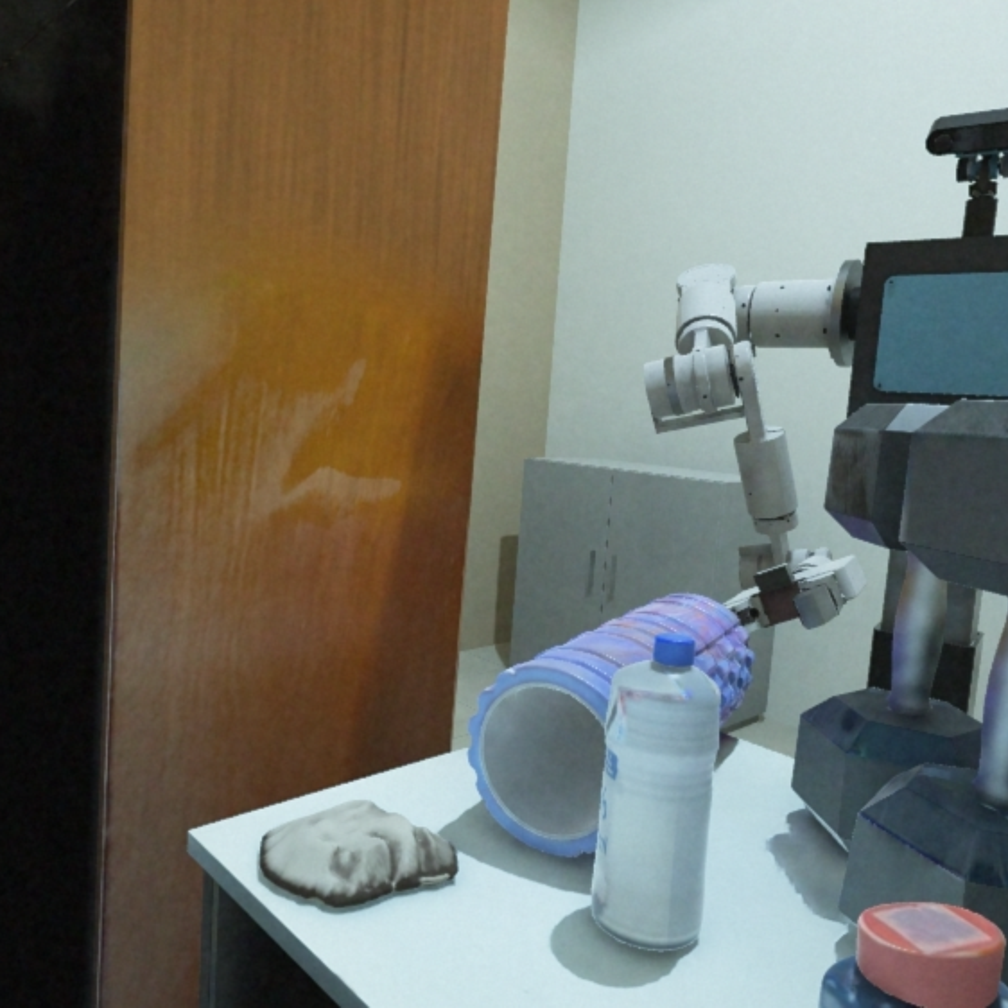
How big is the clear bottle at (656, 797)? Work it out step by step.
Physical size ≈ 16.4 cm
Edge pixels: (644, 948), (667, 665)
Apparent size = √((667 − 644)² + (948 − 665)²) = 284 px
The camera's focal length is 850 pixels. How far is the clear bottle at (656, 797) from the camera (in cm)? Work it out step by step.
Distance = focal length × physical size ÷ apparent size = 850 × 16.4 ÷ 284 = 49.1 cm
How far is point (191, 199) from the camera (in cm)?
71.0
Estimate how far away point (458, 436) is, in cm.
95.5
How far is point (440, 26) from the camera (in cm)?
86.4
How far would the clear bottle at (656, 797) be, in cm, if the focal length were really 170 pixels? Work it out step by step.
Distance = focal length × physical size ÷ apparent size = 170 × 16.4 ÷ 284 = 9.8 cm
